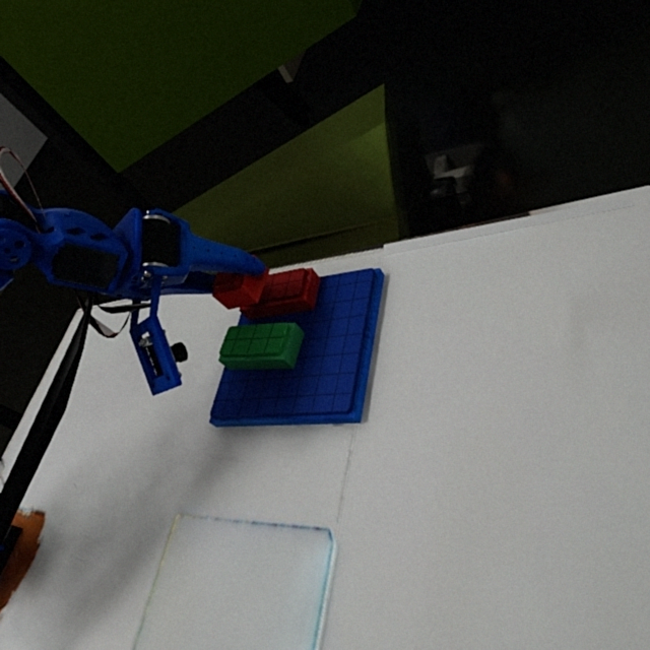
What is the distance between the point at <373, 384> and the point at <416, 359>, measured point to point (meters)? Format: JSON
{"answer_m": 0.036}

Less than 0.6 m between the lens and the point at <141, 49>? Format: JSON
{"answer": false}

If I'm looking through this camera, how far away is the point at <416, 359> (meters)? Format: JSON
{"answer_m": 0.398}

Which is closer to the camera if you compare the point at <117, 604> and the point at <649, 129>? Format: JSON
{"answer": "point at <117, 604>"}

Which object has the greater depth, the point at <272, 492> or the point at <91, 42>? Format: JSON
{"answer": "point at <91, 42>"}

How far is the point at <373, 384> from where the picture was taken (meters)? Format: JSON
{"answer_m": 0.404}

